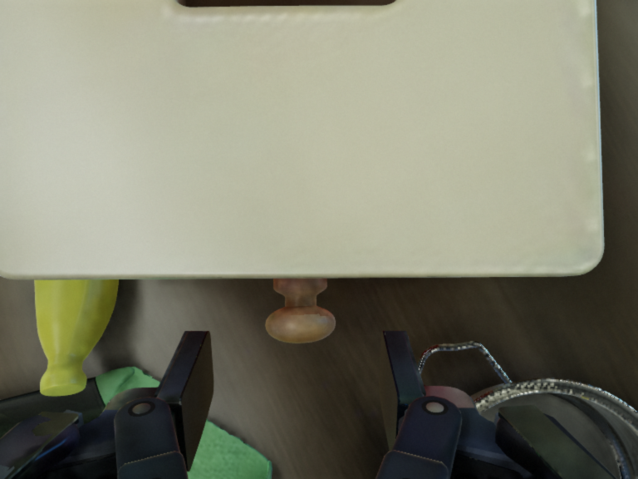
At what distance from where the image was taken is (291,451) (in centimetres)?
24.0

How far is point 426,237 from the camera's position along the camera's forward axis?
135 mm

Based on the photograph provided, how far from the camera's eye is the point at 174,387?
0.139 metres

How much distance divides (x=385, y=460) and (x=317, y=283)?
8.3cm

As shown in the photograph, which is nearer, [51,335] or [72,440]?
[72,440]

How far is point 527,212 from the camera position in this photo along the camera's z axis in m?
0.135

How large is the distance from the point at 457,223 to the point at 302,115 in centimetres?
4.5

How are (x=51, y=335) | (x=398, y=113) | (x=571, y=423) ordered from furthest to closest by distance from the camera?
(x=571, y=423), (x=51, y=335), (x=398, y=113)

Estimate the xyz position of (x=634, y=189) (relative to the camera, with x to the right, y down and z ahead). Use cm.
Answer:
(13.7, -2.2, 24.7)

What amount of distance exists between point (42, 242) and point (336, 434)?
0.151 metres

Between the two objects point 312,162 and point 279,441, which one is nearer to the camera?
point 312,162

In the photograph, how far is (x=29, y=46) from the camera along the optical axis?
140 millimetres

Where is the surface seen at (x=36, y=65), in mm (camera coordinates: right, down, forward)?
(-69, -43, 140)

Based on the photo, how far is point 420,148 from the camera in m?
0.137

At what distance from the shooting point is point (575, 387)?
0.690 feet

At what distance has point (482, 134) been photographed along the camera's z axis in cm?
13.7

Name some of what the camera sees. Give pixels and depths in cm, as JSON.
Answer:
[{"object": "banana", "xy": [64, 336], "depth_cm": 21.4}]

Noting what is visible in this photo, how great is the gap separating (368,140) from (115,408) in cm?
8.8
